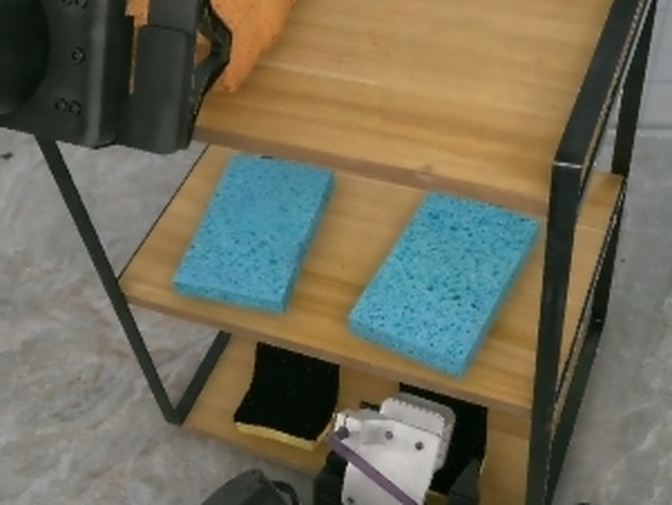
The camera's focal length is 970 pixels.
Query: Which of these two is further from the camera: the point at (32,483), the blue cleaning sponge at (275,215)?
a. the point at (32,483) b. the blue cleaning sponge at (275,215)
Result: a.
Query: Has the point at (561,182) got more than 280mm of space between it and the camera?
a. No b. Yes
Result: b.
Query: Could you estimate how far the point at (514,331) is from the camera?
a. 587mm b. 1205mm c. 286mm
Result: a.
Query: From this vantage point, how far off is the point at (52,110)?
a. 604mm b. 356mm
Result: b.
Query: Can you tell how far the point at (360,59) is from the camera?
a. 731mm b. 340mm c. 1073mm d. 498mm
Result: d.
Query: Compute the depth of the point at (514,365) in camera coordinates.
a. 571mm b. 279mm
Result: a.
